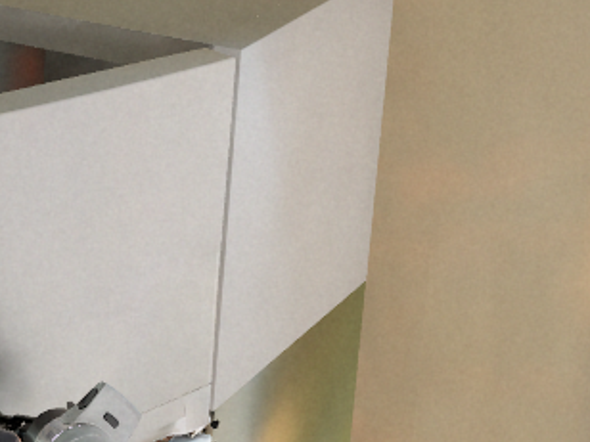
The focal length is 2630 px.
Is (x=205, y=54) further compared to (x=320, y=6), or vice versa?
(x=320, y=6)

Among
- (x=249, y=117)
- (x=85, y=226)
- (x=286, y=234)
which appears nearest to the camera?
(x=85, y=226)

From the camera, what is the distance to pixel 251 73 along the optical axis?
3.471 m

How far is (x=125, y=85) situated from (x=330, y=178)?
27.02 inches

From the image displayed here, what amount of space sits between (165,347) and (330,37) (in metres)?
0.567

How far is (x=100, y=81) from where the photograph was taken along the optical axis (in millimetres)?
3235

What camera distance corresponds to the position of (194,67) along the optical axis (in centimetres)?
332.6

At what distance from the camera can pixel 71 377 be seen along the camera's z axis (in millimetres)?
3298

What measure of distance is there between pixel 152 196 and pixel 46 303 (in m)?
0.206

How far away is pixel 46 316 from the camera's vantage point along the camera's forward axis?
3.232 meters

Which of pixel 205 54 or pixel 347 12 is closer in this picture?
pixel 205 54

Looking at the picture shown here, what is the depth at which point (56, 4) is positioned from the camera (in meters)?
3.558

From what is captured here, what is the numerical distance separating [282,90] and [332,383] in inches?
25.09

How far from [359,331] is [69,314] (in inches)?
37.54

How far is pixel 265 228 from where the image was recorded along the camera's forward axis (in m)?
3.637

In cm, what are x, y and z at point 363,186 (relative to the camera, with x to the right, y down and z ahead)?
(10.3, -5.2, 400.7)

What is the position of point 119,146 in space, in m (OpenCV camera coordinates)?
(-0.216, -0.092, 3.248)

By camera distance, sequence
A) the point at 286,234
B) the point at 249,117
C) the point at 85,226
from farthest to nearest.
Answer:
the point at 286,234
the point at 249,117
the point at 85,226

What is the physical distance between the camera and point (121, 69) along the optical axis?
3289 millimetres

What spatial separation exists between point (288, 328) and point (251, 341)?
0.474ft

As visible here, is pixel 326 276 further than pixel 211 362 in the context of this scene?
Yes

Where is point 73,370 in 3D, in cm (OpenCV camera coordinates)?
(-27.7, 18.7, 329.7)

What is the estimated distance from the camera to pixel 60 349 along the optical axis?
3267 mm
